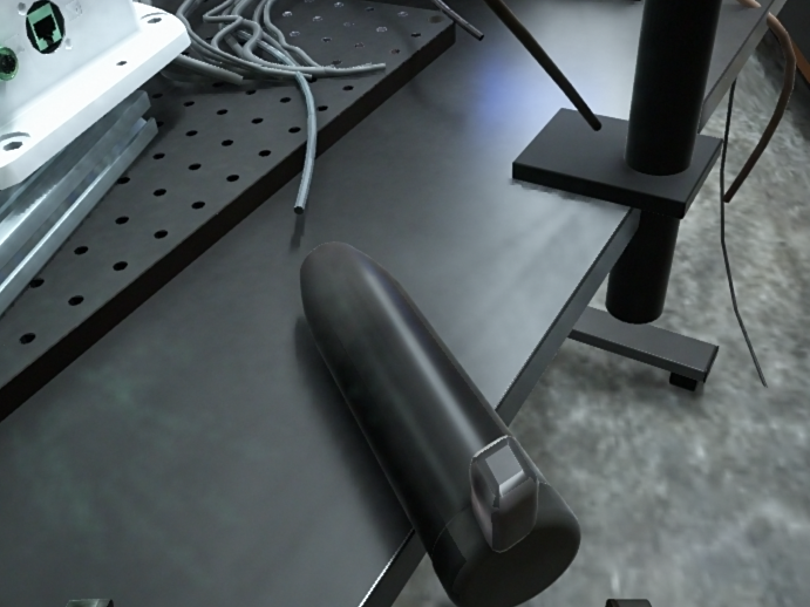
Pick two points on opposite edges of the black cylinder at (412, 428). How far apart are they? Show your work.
Real span ~ 3.8 cm
Opposite edges: (372, 450), (481, 393)
Apparent span = sqrt((481 - 372)**2 + (450 - 393)**2) = 123 px
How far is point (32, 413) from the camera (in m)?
0.306
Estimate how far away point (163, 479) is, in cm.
27.6
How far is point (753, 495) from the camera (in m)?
1.155
